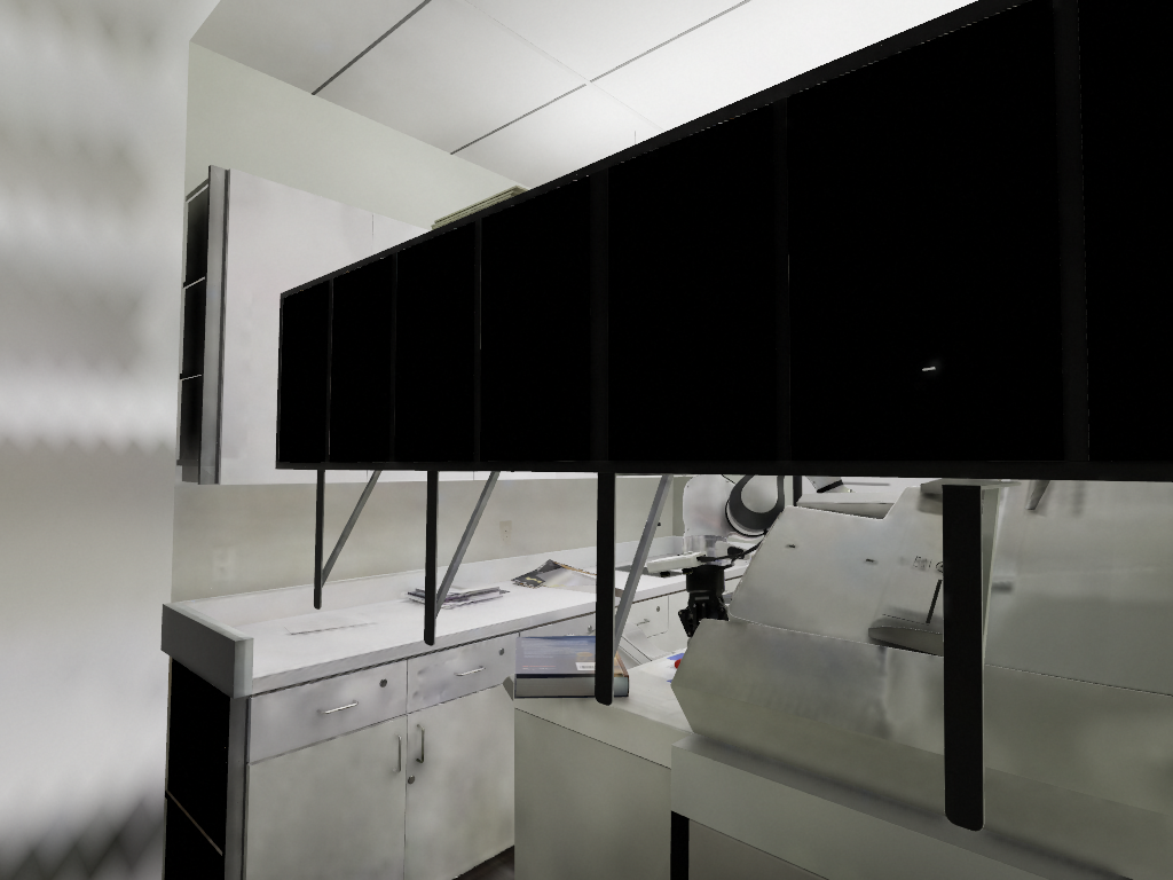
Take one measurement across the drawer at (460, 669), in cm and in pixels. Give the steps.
True span ~ 16.6 cm
Edge pixels: (455, 647), (467, 694)
Span in the image = sqrt((467 - 455)**2 + (694 - 647)**2) = 49 px
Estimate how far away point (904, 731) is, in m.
0.66
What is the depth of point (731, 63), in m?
2.17
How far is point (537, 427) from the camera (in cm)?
92.5
